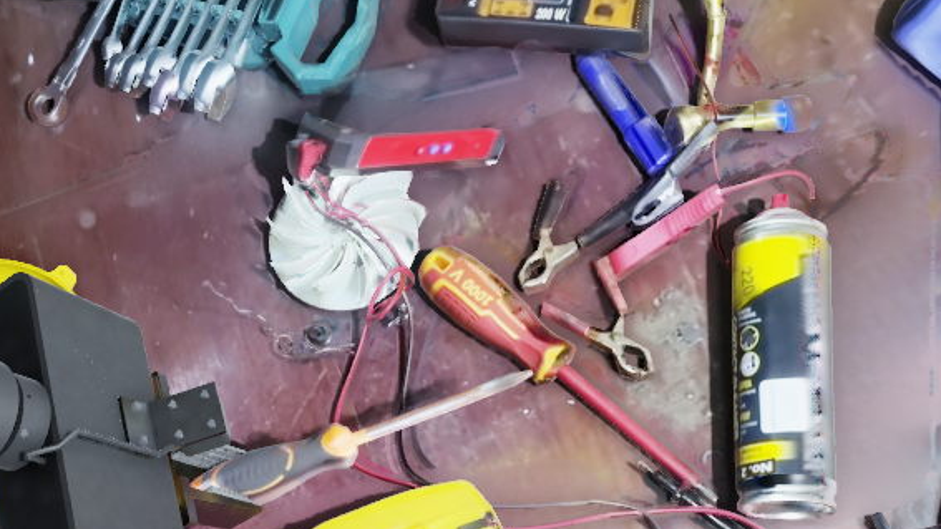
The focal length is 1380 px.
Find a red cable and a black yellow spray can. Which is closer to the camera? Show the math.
Red cable: at (405, 271), depth ≈ 81.9 cm
Black yellow spray can: at (777, 433), depth ≈ 72.7 cm
Depths: 72.7 < 81.9
Closer to the camera: black yellow spray can
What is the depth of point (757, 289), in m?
0.752
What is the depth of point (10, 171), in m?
0.926
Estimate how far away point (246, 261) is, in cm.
87.4
